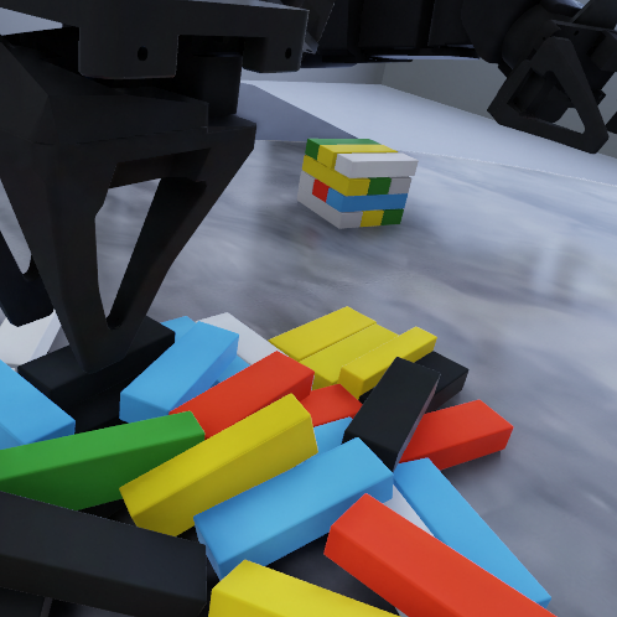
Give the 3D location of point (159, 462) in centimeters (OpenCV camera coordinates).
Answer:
(-3.8, 3.9, 15.8)

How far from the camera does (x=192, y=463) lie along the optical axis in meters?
0.156

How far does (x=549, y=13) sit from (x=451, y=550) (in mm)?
484

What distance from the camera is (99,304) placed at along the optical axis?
0.162 meters

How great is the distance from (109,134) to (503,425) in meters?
0.159

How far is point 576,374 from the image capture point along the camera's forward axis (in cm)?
28.0

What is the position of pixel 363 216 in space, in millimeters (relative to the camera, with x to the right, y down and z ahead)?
(33, -57, 396)

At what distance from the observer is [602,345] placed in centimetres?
31.0

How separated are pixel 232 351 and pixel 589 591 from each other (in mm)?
126

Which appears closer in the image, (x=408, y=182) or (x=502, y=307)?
(x=502, y=307)

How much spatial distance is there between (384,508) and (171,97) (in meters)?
0.112

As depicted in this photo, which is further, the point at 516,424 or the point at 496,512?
the point at 516,424

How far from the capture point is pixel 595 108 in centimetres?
44.0

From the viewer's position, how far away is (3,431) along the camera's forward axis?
159mm

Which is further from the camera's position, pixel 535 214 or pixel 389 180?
pixel 535 214

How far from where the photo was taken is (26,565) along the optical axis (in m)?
0.124

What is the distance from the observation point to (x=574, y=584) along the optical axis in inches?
6.96
